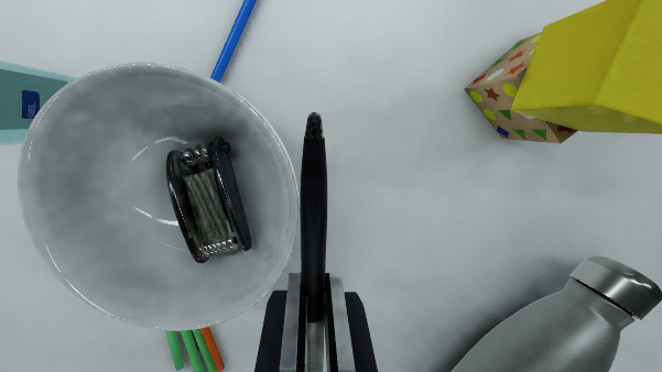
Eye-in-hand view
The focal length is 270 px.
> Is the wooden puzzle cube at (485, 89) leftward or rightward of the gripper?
right
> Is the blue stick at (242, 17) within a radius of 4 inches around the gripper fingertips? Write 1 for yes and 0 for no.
0
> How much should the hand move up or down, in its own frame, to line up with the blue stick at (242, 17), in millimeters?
116 up
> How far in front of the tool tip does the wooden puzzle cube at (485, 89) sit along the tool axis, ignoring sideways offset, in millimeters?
118
